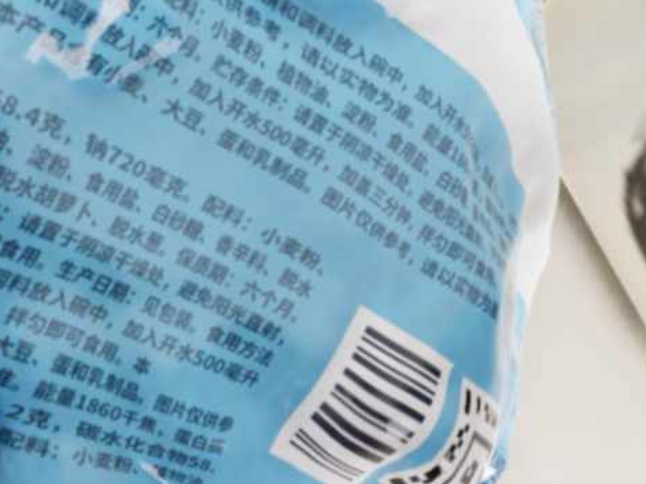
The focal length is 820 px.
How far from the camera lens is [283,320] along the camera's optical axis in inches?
3.54

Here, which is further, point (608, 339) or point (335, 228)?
point (608, 339)

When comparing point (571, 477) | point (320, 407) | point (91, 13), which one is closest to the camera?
point (91, 13)

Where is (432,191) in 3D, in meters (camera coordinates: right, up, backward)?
(0.013, 0.006, -0.094)

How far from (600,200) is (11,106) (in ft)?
0.531

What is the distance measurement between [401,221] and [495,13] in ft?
0.088

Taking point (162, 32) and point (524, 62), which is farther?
point (524, 62)

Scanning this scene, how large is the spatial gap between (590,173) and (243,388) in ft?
0.446

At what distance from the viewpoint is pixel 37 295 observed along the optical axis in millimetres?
78

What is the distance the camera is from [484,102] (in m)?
0.097

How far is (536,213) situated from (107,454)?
74mm

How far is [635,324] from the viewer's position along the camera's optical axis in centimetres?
22.2

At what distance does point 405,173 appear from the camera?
92 mm

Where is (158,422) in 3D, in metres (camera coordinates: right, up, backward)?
(-0.017, -0.019, -0.087)

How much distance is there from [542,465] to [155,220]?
5.57 inches

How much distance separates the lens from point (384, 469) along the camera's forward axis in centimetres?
9.8

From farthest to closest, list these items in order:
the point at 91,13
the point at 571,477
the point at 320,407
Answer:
the point at 571,477
the point at 320,407
the point at 91,13

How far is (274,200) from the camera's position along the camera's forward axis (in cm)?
8.7

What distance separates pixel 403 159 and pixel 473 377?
0.029 meters

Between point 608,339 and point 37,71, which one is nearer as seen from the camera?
point 37,71

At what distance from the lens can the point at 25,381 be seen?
0.079 meters

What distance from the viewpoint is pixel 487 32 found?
94 millimetres

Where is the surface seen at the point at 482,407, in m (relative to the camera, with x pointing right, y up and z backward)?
(0.020, -0.020, -0.100)
